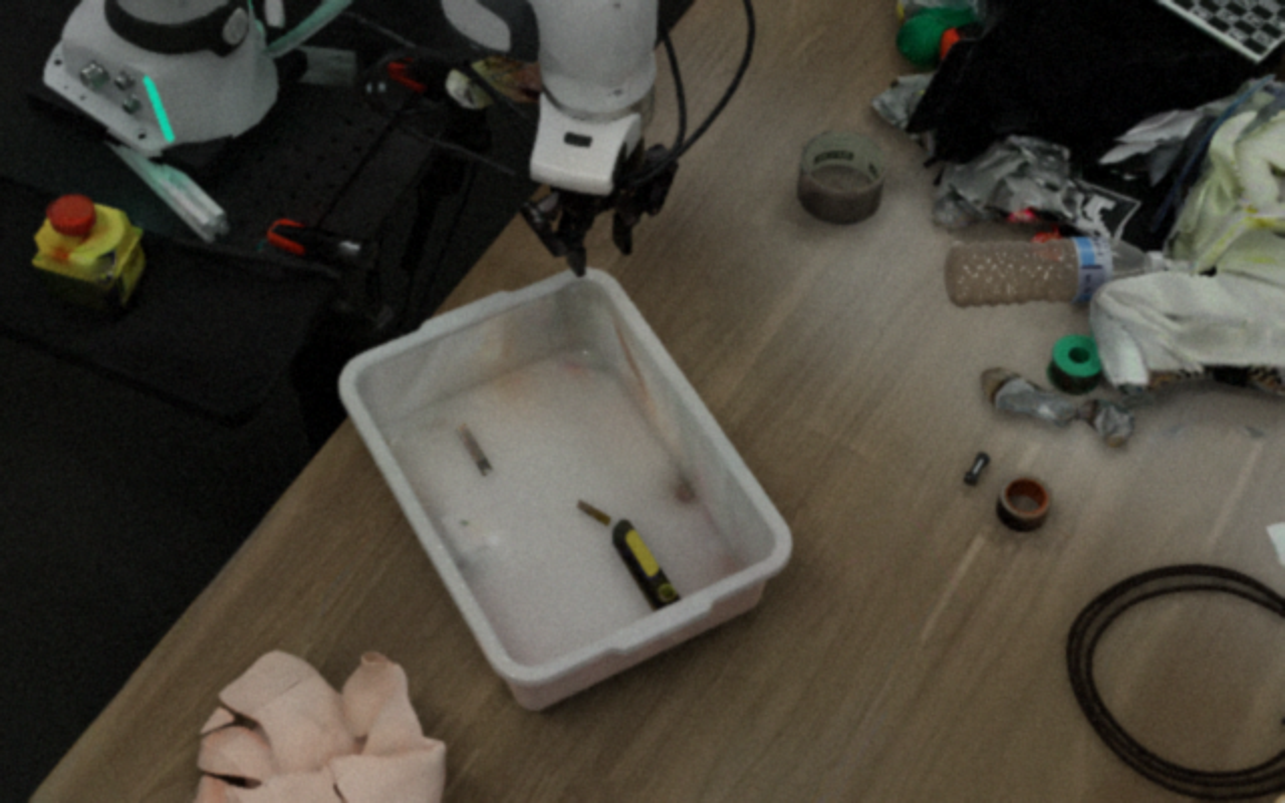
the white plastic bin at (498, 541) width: 0.27 m
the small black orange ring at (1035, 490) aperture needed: 0.05 m
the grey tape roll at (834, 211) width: 0.08 m
